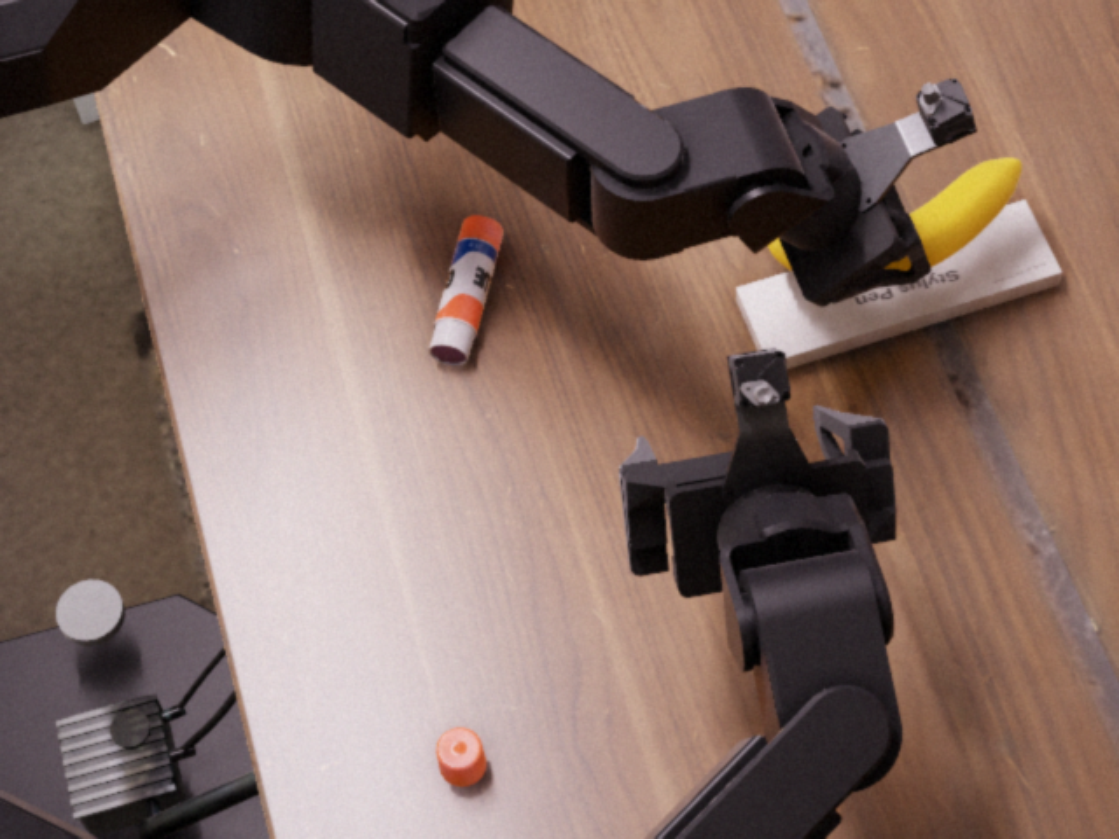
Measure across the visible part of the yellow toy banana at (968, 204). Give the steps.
True size ≈ 3.3 cm
Edge pixels: (952, 183), (986, 228)
Size in the image = sqrt((986 - 952)^2 + (228 - 183)^2) = 56 px
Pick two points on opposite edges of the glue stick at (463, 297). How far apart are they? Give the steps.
True size ≈ 9.9 cm
Edge pixels: (445, 363), (486, 216)
Size in the image = sqrt((486 - 445)^2 + (363 - 216)^2) = 153 px
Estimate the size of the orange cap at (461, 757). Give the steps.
True size ≈ 3.5 cm
Edge pixels: (455, 727), (467, 786)
Size in the image = sqrt((467 - 455)^2 + (786 - 727)^2) = 60 px
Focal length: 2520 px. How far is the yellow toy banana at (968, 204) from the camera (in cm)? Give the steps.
Distance from the camera = focal length * true size / size in the image = 2520 * 3.3 / 56 = 148.5 cm
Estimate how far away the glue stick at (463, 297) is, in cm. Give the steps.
Distance from the camera = focal length * true size / size in the image = 2520 * 9.9 / 153 = 163.1 cm
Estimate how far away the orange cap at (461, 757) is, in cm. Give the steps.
Distance from the camera = focal length * true size / size in the image = 2520 * 3.5 / 60 = 147.0 cm
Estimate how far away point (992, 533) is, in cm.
148.5
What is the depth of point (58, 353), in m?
2.608
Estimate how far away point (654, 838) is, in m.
1.172
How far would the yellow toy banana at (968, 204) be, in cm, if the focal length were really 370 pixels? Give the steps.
Distance from the camera = focal length * true size / size in the image = 370 * 3.3 / 56 = 21.8 cm
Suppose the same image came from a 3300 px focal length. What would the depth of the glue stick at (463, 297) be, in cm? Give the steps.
Distance from the camera = focal length * true size / size in the image = 3300 * 9.9 / 153 = 213.5 cm
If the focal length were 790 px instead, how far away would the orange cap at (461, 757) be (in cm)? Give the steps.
Distance from the camera = focal length * true size / size in the image = 790 * 3.5 / 60 = 46.1 cm
